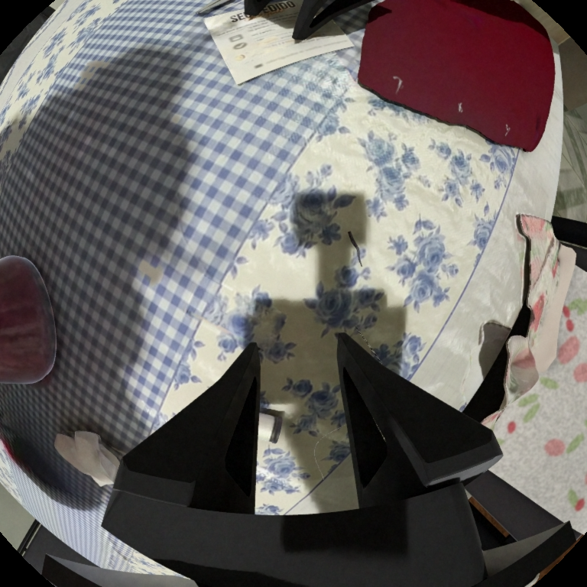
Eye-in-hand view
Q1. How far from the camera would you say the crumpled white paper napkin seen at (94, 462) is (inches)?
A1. ~6.4 inches

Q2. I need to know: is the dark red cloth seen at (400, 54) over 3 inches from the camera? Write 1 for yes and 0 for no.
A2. 1

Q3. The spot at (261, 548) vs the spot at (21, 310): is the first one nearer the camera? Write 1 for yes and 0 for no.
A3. 1

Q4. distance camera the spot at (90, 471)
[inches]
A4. ~6.6 inches

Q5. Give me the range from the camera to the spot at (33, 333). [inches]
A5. ~5.6 inches

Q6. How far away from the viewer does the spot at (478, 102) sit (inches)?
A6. ~5.2 inches

